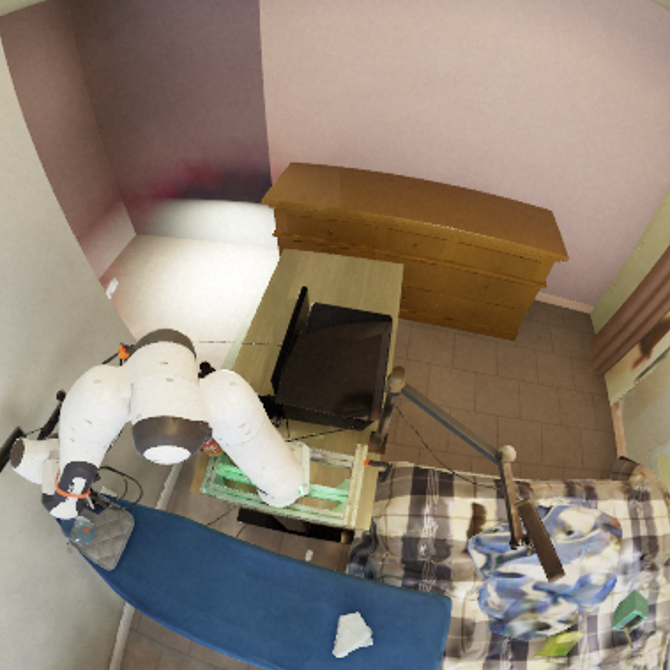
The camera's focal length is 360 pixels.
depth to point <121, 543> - 85.1cm.
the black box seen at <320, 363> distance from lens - 116.4cm.
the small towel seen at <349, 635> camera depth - 71.2cm.
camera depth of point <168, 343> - 52.1cm.
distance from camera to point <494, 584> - 90.7cm.
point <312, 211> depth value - 200.6cm.
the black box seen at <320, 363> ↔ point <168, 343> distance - 68.1cm.
